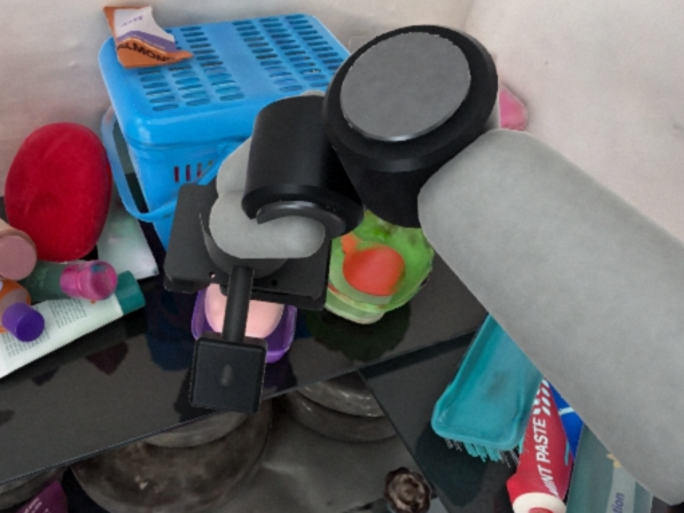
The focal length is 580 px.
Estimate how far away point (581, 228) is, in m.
0.17
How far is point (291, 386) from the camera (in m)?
0.44
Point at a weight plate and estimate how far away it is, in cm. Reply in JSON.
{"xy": [154, 489], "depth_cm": 61.7}
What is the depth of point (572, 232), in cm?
17.2
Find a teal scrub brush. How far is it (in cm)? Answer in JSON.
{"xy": [490, 377], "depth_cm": 43.4}
